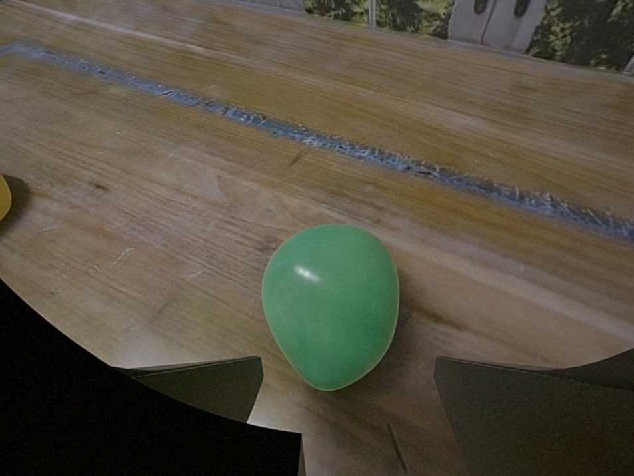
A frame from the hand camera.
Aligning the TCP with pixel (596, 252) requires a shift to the right.
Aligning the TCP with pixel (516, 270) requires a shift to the right.
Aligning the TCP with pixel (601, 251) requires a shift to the right.
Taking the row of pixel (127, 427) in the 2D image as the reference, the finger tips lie above it.
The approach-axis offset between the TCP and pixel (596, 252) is 0.09 m.
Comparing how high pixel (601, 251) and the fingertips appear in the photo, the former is higher.
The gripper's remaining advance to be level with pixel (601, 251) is 0.09 m.
